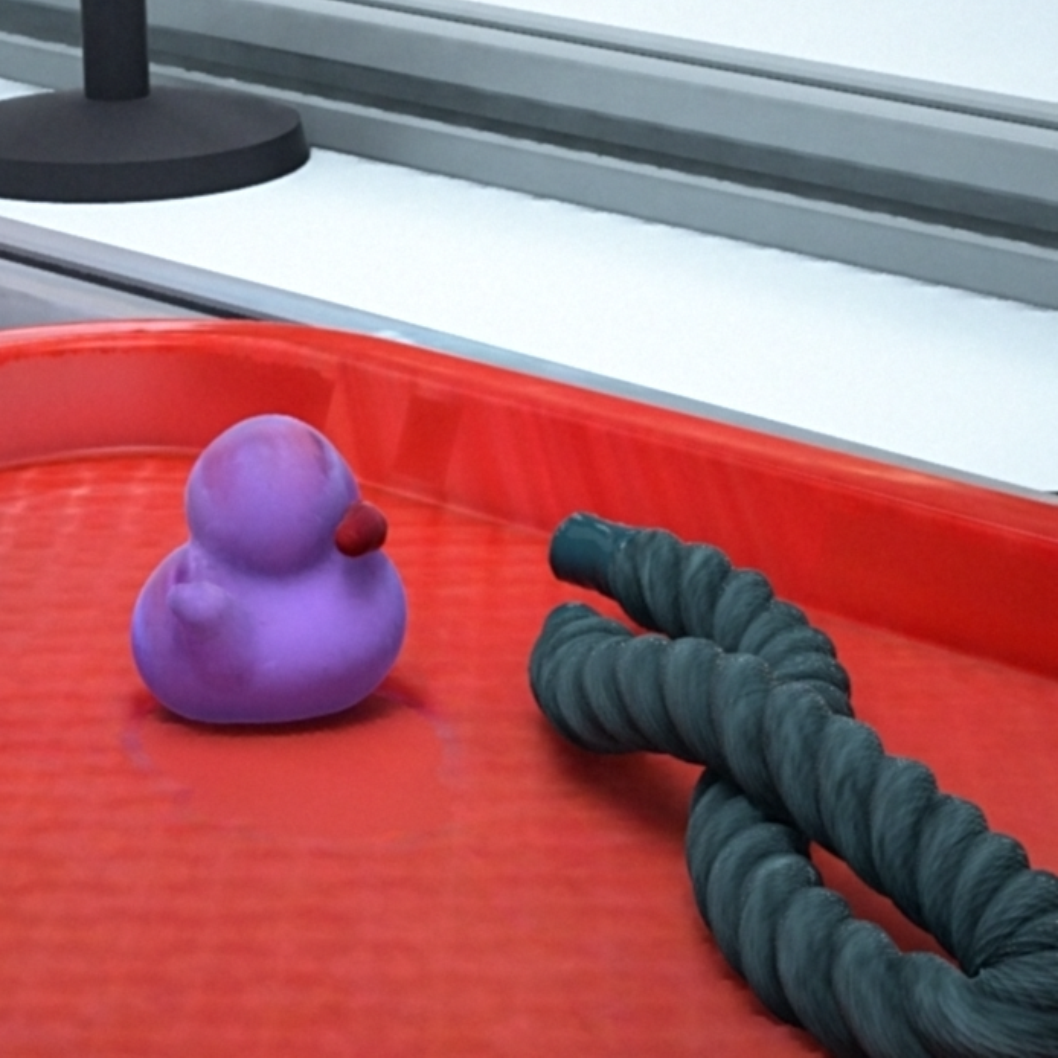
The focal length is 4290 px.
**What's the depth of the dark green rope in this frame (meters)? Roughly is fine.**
Around 0.44 m.

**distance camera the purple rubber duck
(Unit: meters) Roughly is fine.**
Around 0.49 m.

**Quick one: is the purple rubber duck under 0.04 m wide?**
Yes.

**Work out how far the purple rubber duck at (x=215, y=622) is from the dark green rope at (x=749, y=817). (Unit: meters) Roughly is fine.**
Around 0.08 m.

